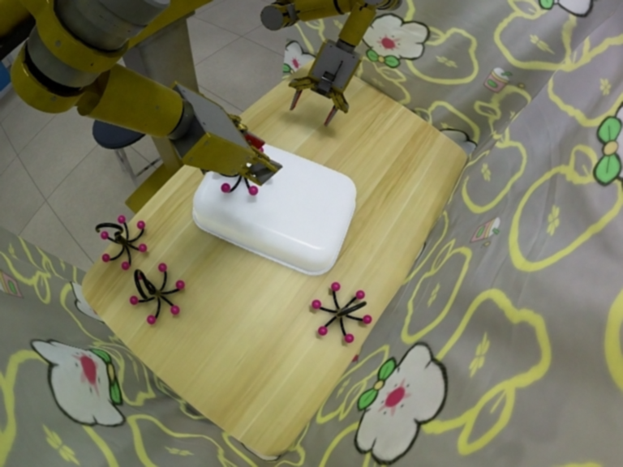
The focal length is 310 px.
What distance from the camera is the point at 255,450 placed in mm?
514

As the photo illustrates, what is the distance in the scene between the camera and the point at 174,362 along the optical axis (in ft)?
1.820

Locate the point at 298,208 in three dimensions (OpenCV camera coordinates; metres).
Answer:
(-0.028, -0.051, 0.628)

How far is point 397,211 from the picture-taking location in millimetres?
751

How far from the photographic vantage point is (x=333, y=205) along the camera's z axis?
0.641m

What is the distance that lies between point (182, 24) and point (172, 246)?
48.4cm

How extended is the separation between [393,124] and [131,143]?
98.3cm

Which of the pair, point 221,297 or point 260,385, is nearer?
point 260,385

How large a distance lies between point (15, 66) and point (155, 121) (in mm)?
131

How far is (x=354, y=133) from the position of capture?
2.690 feet

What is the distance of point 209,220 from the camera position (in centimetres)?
61.6

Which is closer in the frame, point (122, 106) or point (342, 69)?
point (122, 106)

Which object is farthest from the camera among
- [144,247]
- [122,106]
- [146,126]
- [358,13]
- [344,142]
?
[344,142]

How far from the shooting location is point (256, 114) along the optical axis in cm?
79.7

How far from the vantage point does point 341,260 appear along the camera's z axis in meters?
0.685

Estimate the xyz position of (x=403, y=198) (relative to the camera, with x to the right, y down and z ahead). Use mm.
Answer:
(239, -92, 768)

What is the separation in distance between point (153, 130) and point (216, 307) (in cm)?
45.3

